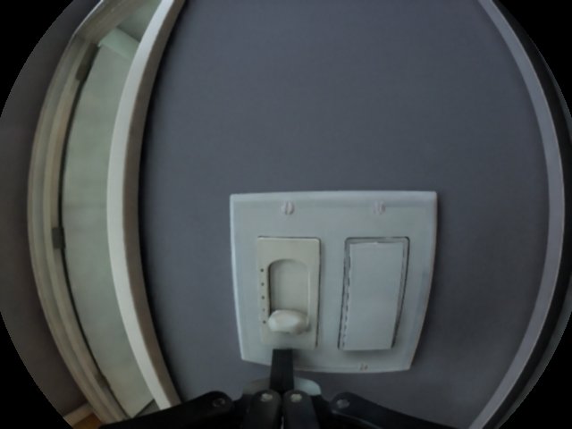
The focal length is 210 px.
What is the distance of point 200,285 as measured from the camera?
126 millimetres

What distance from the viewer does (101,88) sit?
1.889 feet

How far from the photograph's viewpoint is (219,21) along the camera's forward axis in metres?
0.12

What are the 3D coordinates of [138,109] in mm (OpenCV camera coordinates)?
(-124, -88, 128)

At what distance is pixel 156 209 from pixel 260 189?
84mm

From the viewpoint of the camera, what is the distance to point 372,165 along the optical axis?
10.0 cm

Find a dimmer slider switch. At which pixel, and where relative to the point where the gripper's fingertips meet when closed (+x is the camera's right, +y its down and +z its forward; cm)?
[280, 319], offset (-0.1, -3.2, -0.3)

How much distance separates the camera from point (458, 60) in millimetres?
80

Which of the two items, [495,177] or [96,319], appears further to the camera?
[96,319]

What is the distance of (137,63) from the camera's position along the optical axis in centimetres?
13.8

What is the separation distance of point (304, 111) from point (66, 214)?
0.99 m

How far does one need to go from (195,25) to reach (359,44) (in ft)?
0.51

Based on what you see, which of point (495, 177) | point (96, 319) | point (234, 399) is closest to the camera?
point (495, 177)

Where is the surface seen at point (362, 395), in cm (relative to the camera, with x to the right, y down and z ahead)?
(5.5, 13.0, 10.2)

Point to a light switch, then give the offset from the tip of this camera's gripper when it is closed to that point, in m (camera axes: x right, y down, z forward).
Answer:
(375, 307), offset (0.049, -0.040, -0.012)

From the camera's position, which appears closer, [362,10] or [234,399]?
[362,10]

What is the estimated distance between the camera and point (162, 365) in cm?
14.0

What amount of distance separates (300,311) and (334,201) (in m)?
0.06

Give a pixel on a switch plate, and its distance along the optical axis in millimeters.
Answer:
[292,251], 104 millimeters

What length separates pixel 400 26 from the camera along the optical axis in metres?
0.09
